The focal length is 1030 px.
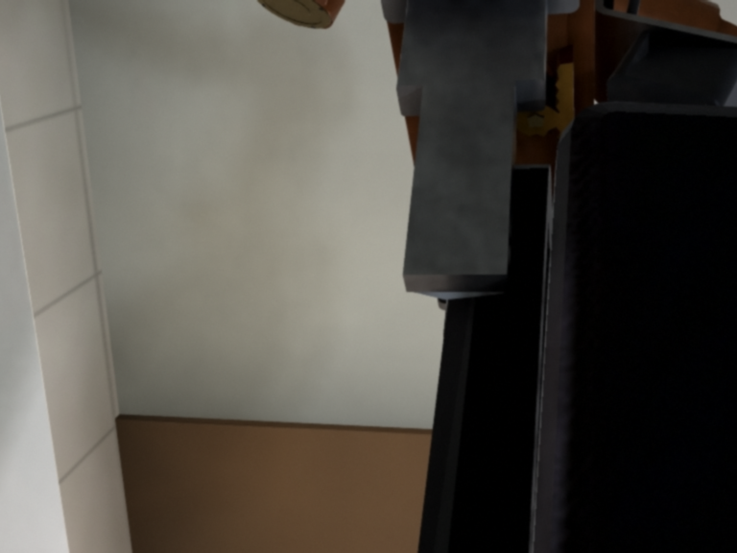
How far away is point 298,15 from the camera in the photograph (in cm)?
69.0

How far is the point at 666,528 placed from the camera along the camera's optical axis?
0.12 m

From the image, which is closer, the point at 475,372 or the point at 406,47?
the point at 475,372

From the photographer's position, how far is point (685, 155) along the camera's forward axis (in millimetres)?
157

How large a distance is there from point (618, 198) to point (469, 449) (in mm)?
43

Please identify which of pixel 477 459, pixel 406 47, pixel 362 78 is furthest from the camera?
pixel 362 78

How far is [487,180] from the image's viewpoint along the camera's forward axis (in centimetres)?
16.5

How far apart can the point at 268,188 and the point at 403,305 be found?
0.36 meters

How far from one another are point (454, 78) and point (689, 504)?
8.6 centimetres

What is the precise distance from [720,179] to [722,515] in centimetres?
5.4

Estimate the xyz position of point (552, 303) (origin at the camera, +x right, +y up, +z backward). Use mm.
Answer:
(26, -4, -148)

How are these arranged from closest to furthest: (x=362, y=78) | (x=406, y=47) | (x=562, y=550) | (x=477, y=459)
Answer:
1. (x=562, y=550)
2. (x=477, y=459)
3. (x=406, y=47)
4. (x=362, y=78)

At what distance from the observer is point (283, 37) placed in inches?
76.93

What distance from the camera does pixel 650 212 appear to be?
0.495 feet

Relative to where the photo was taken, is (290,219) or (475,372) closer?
(475,372)

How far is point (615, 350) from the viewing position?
13.7 cm

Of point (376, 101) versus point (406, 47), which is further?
point (376, 101)

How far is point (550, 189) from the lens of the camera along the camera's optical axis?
0.18m

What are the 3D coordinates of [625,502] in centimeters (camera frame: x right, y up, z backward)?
(3.1, -2.7, -12.4)

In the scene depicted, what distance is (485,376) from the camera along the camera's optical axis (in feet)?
0.50

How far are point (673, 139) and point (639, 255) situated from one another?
0.078ft

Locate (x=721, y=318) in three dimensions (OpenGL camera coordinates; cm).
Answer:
(4.8, -0.6, -13.9)

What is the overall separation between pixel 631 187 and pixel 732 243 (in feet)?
0.06
